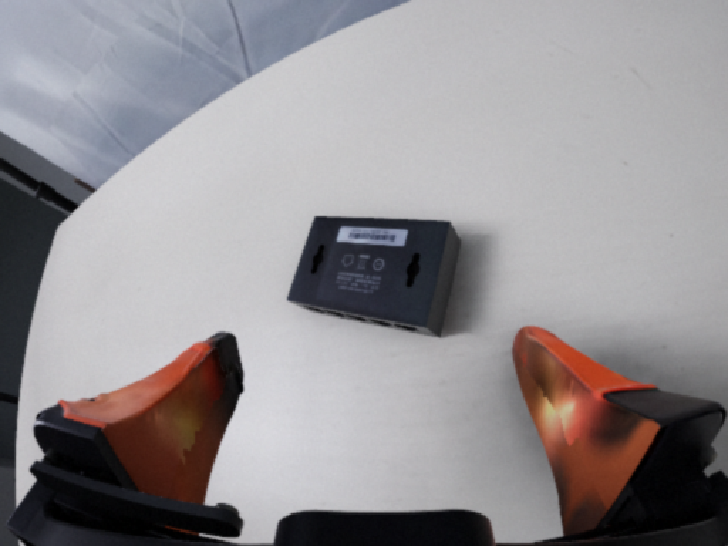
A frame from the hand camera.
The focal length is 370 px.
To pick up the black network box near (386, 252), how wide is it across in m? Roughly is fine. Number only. 0.06
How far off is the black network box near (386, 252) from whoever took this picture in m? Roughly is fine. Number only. 0.18
